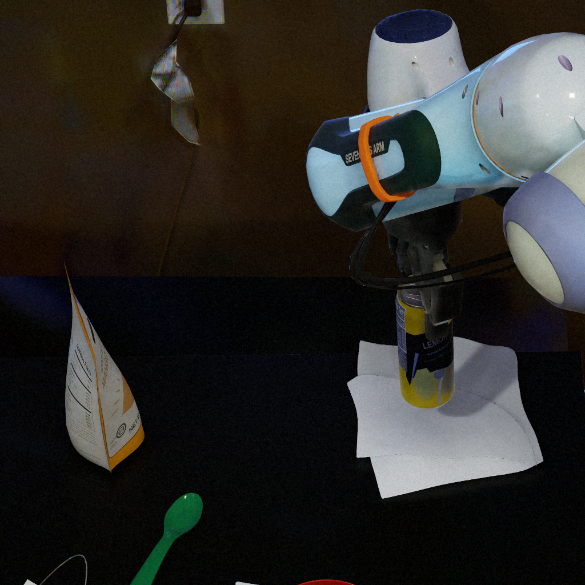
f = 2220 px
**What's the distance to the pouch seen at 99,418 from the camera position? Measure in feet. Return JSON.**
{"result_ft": 7.2}

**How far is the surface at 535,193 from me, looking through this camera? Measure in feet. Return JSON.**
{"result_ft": 5.0}

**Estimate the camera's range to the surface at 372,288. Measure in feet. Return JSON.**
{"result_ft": 9.4}

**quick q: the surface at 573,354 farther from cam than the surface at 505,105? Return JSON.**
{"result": true}

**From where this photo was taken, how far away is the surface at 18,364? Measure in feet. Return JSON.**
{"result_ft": 7.8}

